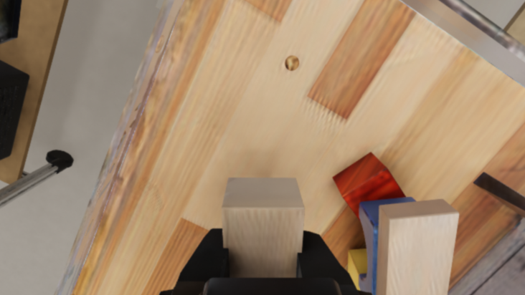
[request] Compute the lateral displacement of the red cube at <364, 181> from the center of the fingertips. (in m)
[reply] 0.057 meters to the right
[request] Tell me how far into the scene the red cube at <364, 181> sits, measured from the camera. (in m)
[reply] Approx. 0.180 meters
[request] In the tool frame, what's the up-or-down component of the offset to the red cube at <364, 181> from the tool axis (m)?
[reply] 0.013 meters up
